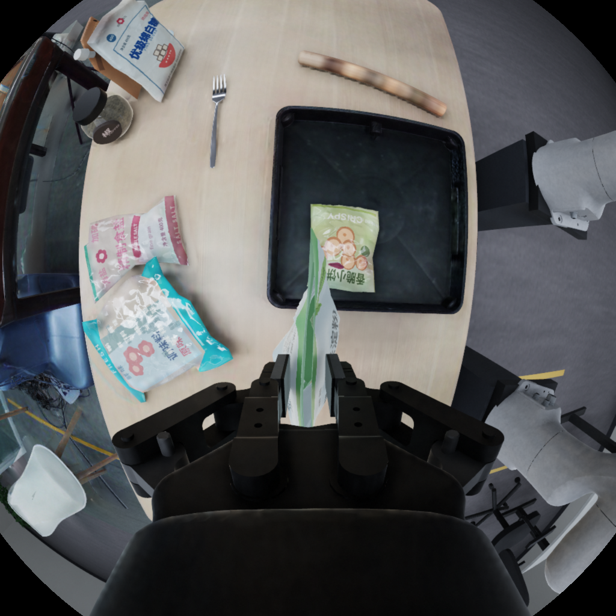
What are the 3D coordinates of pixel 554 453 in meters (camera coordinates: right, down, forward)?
(0.380, 0.224, 0.232)

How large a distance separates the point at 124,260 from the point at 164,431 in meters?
0.319

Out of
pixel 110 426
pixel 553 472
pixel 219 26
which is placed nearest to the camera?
pixel 553 472

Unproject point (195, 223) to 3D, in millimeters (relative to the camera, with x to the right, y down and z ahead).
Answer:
(-164, -123, 346)

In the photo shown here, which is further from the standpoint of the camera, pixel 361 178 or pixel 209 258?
pixel 209 258

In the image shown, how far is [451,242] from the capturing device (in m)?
0.350

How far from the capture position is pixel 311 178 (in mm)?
333

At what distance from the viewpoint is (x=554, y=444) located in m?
0.243

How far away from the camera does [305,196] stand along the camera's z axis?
33.8 cm

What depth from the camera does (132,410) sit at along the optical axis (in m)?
0.403

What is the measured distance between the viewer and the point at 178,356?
0.335 metres

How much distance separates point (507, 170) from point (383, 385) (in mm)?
570

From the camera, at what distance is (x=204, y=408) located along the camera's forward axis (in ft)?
0.293

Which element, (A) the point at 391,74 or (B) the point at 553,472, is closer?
(B) the point at 553,472

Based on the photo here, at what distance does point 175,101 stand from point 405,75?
388 millimetres

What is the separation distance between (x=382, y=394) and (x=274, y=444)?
0.059m

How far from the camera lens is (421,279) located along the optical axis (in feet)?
1.185
